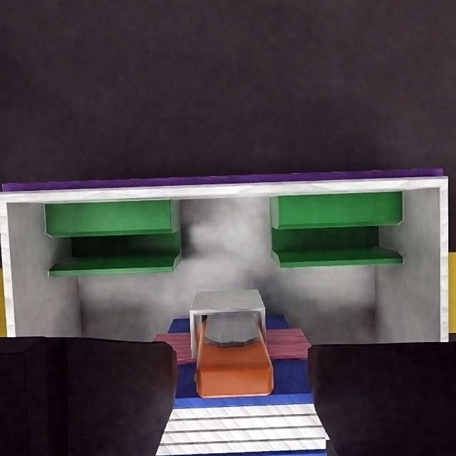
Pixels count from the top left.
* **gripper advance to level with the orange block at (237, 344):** 0.7 centimetres
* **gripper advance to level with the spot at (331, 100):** 10.2 centimetres
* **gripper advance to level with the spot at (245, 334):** 1.3 centimetres
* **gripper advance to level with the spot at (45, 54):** 10.0 centimetres
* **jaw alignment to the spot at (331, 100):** right by 5.1 centimetres / up by 10.2 centimetres
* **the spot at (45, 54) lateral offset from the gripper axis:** left by 10.2 centimetres
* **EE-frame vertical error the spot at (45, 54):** up by 12.6 centimetres
